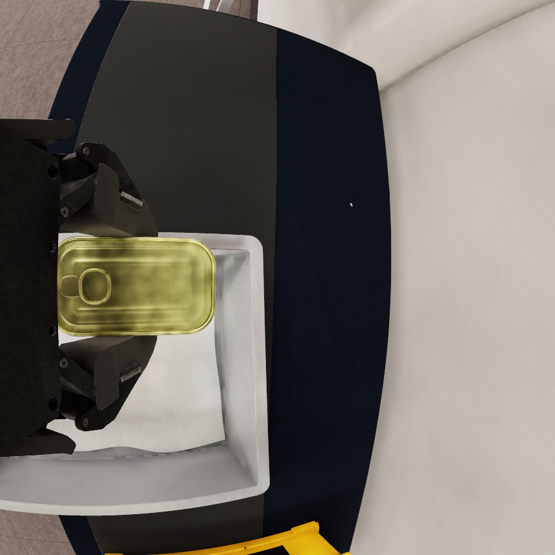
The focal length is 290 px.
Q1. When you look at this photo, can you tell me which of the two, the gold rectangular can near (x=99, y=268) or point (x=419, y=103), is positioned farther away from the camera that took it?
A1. point (x=419, y=103)

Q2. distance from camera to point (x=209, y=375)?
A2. 369 millimeters

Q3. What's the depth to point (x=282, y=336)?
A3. 424 millimeters

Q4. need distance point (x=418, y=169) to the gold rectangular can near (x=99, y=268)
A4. 612 millimeters

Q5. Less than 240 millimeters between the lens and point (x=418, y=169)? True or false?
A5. false

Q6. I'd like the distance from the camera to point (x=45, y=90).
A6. 786 millimeters

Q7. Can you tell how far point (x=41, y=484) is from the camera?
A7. 202 millimeters

